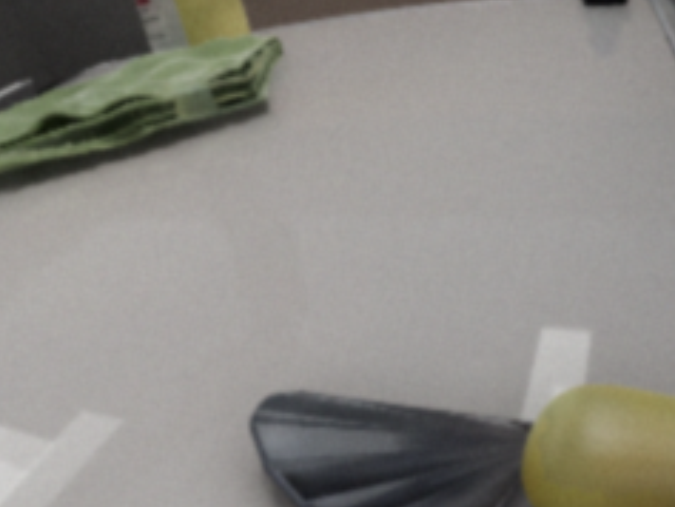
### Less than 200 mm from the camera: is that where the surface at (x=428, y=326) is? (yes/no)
Yes

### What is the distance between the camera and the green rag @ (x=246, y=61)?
Approximately 287 mm

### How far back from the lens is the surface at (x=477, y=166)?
Approximately 166 mm

